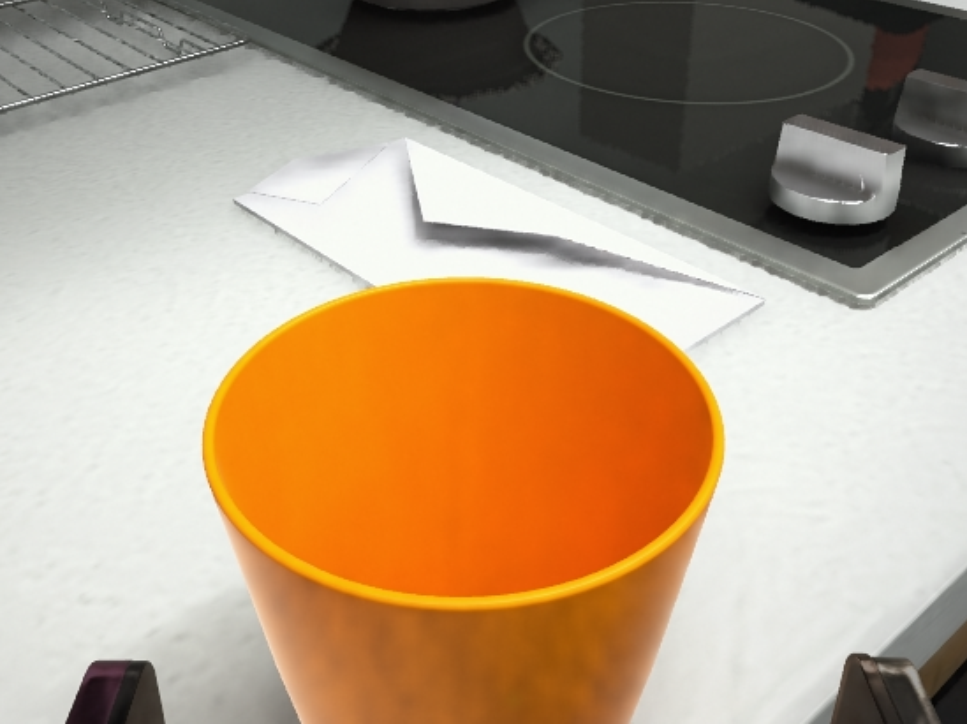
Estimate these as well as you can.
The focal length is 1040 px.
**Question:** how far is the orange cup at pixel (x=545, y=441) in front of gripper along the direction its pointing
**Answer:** Approximately 51 millimeters

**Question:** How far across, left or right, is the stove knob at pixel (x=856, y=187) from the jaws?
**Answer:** Right: 128 millimeters

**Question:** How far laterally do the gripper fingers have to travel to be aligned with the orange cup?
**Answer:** Right: 11 millimeters

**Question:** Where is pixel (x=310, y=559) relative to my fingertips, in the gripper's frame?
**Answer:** Left: 31 millimeters / down: 20 millimeters / forward: 36 millimeters

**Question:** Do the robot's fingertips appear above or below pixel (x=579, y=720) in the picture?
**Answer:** Above

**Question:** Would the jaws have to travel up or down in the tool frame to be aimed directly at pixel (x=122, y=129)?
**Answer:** Down

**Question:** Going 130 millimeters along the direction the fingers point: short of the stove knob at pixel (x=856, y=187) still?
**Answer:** Yes

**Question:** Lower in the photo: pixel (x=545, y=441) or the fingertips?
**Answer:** The fingertips

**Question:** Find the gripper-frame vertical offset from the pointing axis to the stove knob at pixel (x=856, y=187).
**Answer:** Down: 24 millimeters

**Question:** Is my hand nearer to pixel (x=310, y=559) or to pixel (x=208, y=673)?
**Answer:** Pixel (x=310, y=559)

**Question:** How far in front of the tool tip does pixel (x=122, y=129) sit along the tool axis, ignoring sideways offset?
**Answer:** Approximately 325 millimeters

